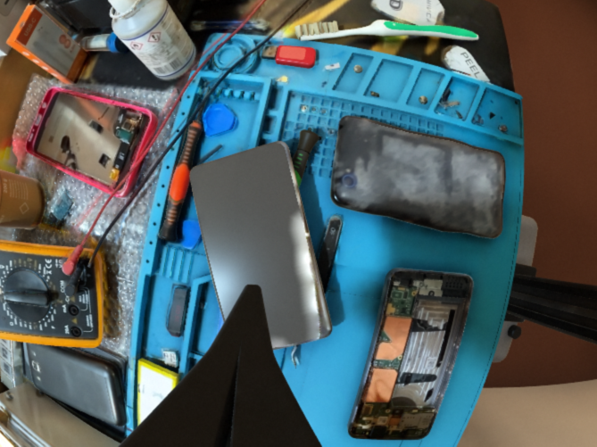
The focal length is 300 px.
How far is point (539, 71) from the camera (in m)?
0.963
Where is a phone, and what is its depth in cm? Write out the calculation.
Location: (263, 202)
Endpoints: (208, 262), (310, 237)
Size in the image = √((310 − 208)² + (262 − 237)²) = 105 px
True size ≈ 7.3 cm
Depth = focal length × true size / size in the image = 300 × 7.3 / 105 = 20.9 cm
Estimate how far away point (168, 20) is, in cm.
19.1
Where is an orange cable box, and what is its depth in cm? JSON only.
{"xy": [37, 39], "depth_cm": 18.9}
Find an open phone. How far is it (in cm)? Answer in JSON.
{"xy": [438, 323], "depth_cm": 19.6}
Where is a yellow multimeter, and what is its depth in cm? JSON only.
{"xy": [50, 293], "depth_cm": 18.3}
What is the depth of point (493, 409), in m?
0.630
